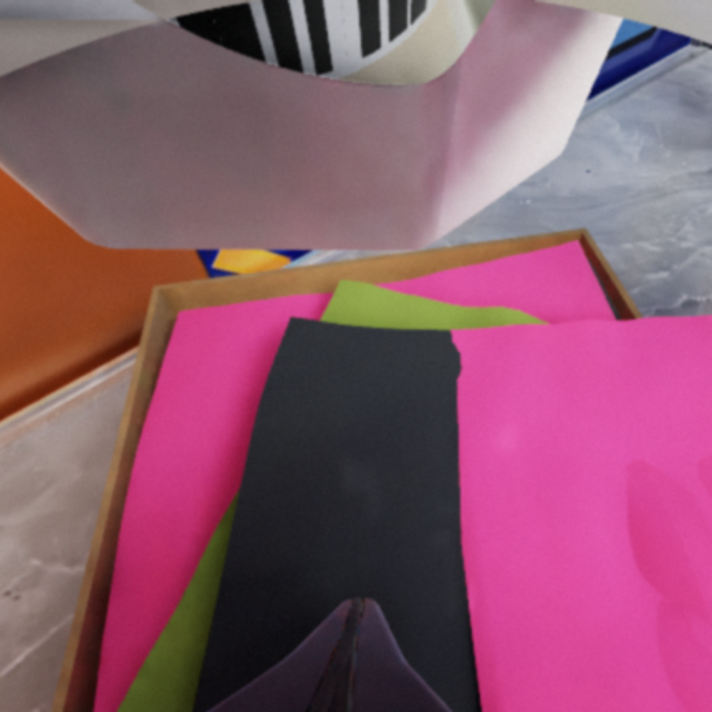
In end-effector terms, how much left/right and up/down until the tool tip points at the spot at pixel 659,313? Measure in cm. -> right by 15.2 cm, up by 6.3 cm
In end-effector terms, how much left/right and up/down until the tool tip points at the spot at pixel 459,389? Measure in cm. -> right by 2.8 cm, up by 4.0 cm
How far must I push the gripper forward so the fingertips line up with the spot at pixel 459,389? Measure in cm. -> 5.9 cm
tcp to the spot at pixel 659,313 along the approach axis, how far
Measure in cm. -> 16.9 cm
